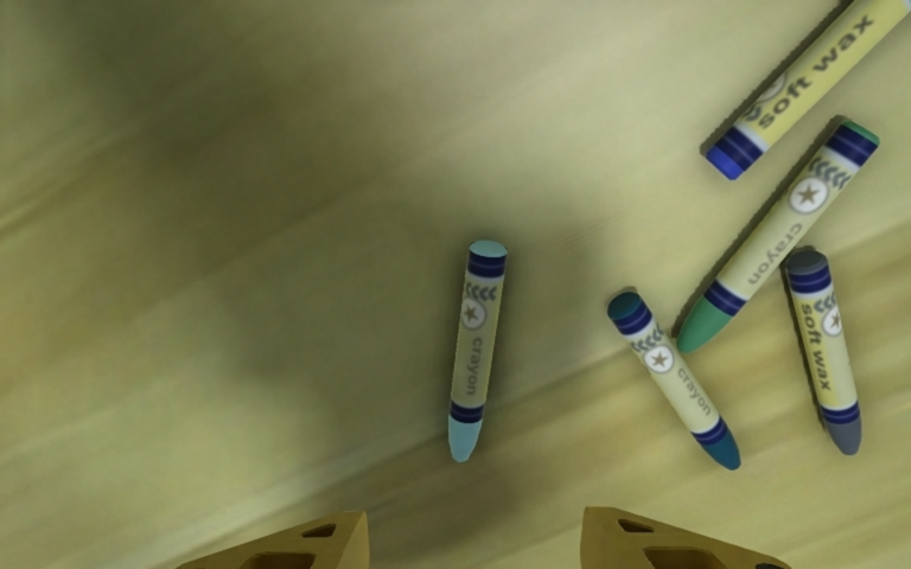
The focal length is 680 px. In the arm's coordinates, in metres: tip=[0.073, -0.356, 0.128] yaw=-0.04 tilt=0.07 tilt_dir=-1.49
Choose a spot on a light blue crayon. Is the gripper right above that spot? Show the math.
Light blue crayon: pixel (486, 280)
Going straight down, the gripper lands at: (469, 364)
Gap right in the image ~ 0.005 m
Gap up in the image ~ 0.026 m
Image right, in the arm's axes = (cos(yaw), sin(yaw)) = (cos(-0.04), sin(-0.04)) = (0.999, -0.040)
Image up, in the arm's axes = (-sin(yaw), cos(yaw)) = (0.040, 0.999)
Move = gap right * image right + gap up * image up = 0.005 * (0.999, -0.040) + 0.026 * (0.040, 0.999) = (0.006, 0.026) m
Goal = tip + move = (0.073, -0.356) + (0.006, 0.026) = (0.079, -0.330) m
Distance to move = sqrt(0.006**2 + 0.026**2) = 0.027 m
Lined up (within 0.02 m)? 0.027 >= 0.02, so no
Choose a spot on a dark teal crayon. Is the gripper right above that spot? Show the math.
Dark teal crayon: pixel (681, 390)
Going straight down, the gripper lands at: (469, 364)
Gap right in the image ~ 0.061 m
Gap up in the image ~ -0.010 m
Image right, in the arm's axes = (cos(yaw), sin(yaw)) = (cos(-0.04), sin(-0.04)) = (0.999, -0.040)
Image up, in the arm's axes = (-sin(yaw), cos(yaw)) = (0.040, 0.999)
Move = gap right * image right + gap up * image up = 0.061 * (0.999, -0.040) + (-0.010) * (0.040, 0.999) = (0.061, -0.012) m
Goal = tip + move = (0.073, -0.356) + (0.061, -0.012) = (0.134, -0.368) m
Distance to move = sqrt(0.061**2 + (-0.012)**2) = 0.062 m
Lined up (within 0.02 m)? 0.062 >= 0.02, so no
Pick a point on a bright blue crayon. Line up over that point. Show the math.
Bright blue crayon: pixel (794, 100)
Going straight down, the gripper lands at: (469, 364)
Gap right in the image ~ 0.075 m
Gap up in the image ~ 0.073 m
Image right, in the arm's axes = (cos(yaw), sin(yaw)) = (cos(-0.04), sin(-0.04)) = (0.999, -0.040)
Image up, in the arm's axes = (-sin(yaw), cos(yaw)) = (0.040, 0.999)
Move = gap right * image right + gap up * image up = 0.075 * (0.999, -0.040) + 0.073 * (0.040, 0.999) = (0.078, 0.070) m
Goal = tip + move = (0.073, -0.356) + (0.078, 0.070) = (0.151, -0.286) m
Distance to move = sqrt(0.078**2 + 0.070**2) = 0.105 m
Already lined up (within 0.02 m)? 0.105 >= 0.02, so no
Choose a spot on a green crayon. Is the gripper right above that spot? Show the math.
Green crayon: pixel (825, 176)
Going straight down, the gripper lands at: (469, 364)
Gap right in the image ~ 0.087 m
Gap up in the image ~ 0.055 m
Image right, in the arm's axes = (cos(yaw), sin(yaw)) = (cos(-0.04), sin(-0.04)) = (0.999, -0.040)
Image up, in the arm's axes = (-sin(yaw), cos(yaw)) = (0.040, 0.999)
Move = gap right * image right + gap up * image up = 0.087 * (0.999, -0.040) + 0.055 * (0.040, 0.999) = (0.089, 0.051) m
Goal = tip + move = (0.073, -0.356) + (0.089, 0.051) = (0.162, -0.305) m
Distance to move = sqrt(0.089**2 + 0.051**2) = 0.103 m
Lined up (within 0.02 m)? 0.103 >= 0.02, so no
